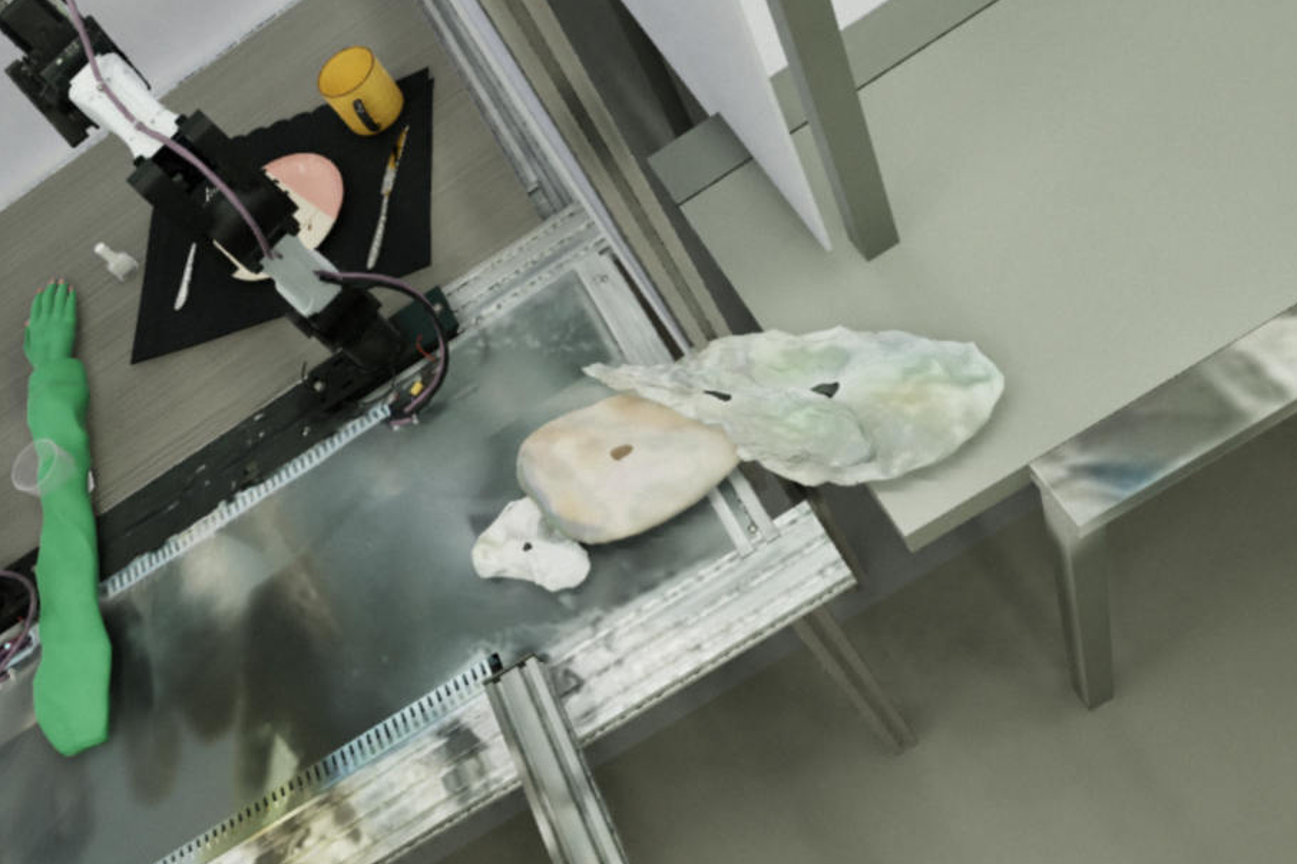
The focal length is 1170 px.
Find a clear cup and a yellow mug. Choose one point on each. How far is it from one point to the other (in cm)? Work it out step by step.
Clear cup: pixel (30, 463), depth ≈ 151.9 cm
Yellow mug: pixel (350, 78), depth ≈ 164.2 cm
Difference across the image ≈ 66.5 cm
Depth difference = 164.2 - 151.9 = 12.3 cm
Distance = √(difference across the image² + depth difference²) = √(66.5² + 12.3²) = 67.6 cm
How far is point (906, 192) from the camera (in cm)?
125.5
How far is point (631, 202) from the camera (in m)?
1.03
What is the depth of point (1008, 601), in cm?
178.0
